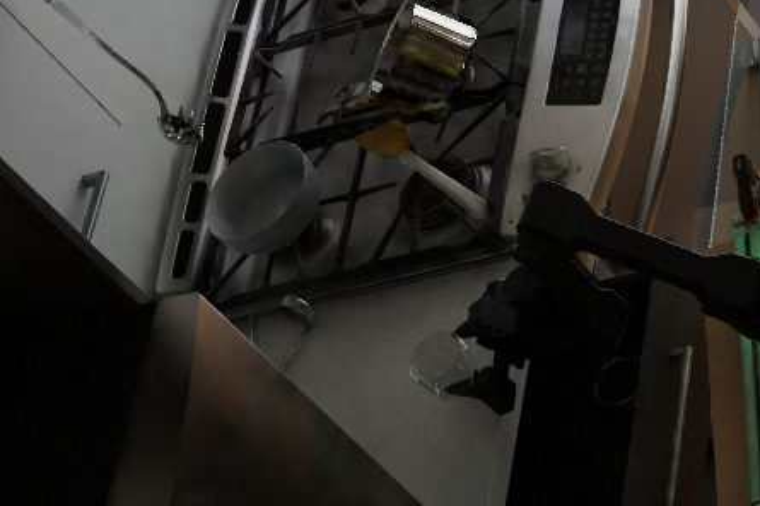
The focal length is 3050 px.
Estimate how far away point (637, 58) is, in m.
4.383
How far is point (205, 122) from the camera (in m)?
4.646
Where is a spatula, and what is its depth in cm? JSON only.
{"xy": [380, 139], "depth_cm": 442.2}
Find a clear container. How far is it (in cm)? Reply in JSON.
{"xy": [439, 361], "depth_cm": 413.2}
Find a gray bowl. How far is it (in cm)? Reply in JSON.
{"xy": [287, 180], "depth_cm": 448.7}
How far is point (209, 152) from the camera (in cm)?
461.2
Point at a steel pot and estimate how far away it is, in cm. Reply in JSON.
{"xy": [412, 65], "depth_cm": 433.0}
